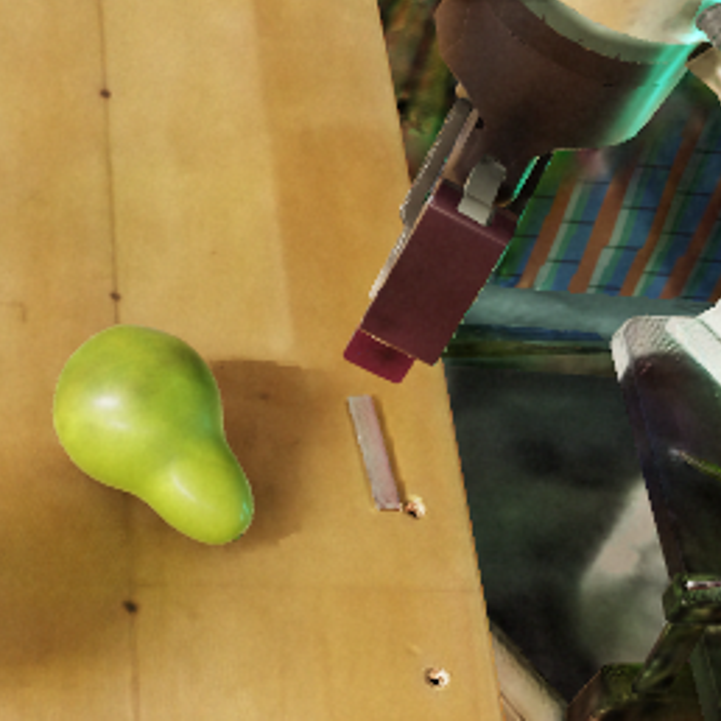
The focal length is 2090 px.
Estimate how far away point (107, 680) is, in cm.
77.9
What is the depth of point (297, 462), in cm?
86.7
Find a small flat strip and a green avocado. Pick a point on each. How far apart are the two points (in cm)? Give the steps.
Small flat strip: pixel (381, 470), depth ≈ 87.0 cm
Green avocado: pixel (115, 409), depth ≈ 79.8 cm
Offset in the image plane ≈ 10.4 cm
Depth offset = 87.0 − 79.8 = 7.2 cm
Straight-line distance = √(offset in the image plane² + depth offset²) = √(10.4² + 7.2²) = 12.6 cm
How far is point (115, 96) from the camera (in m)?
0.988
